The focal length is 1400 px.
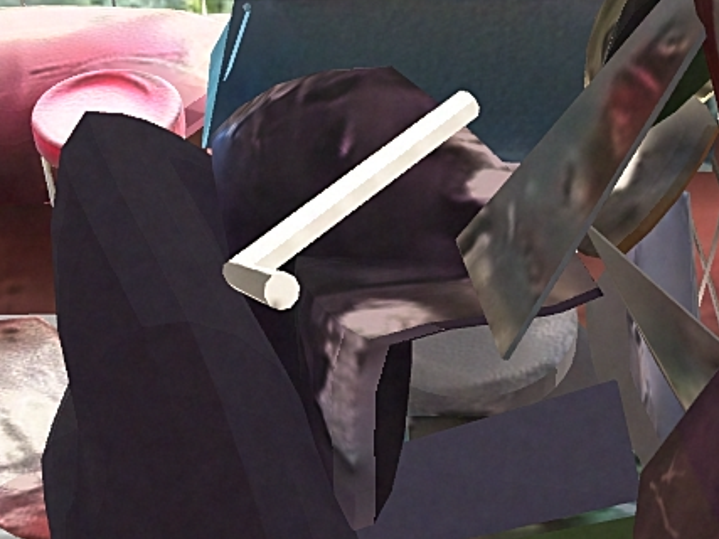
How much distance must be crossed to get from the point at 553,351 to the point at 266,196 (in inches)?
10.86

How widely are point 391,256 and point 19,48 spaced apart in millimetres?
535

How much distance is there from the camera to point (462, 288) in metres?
0.324

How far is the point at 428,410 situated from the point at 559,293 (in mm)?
304

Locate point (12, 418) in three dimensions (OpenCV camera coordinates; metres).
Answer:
(-0.178, 0.076, 0.721)

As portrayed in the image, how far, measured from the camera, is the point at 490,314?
0.312 m

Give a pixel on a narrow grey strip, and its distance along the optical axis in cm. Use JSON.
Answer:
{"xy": [549, 224], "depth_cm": 30.2}

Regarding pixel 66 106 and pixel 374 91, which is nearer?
pixel 374 91

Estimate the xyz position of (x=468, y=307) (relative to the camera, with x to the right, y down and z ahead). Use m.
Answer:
(0.025, 0.009, 0.317)

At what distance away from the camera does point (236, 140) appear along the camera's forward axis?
0.405m

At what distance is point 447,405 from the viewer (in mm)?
613

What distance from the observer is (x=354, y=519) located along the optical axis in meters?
0.337

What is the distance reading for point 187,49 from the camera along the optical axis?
833mm

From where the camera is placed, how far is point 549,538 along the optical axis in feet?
1.867

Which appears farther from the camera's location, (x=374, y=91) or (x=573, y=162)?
(x=374, y=91)

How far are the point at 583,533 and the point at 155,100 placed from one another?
352mm

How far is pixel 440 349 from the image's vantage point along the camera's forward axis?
2.063ft

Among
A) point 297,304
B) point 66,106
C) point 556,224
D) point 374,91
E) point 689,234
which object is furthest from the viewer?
point 66,106
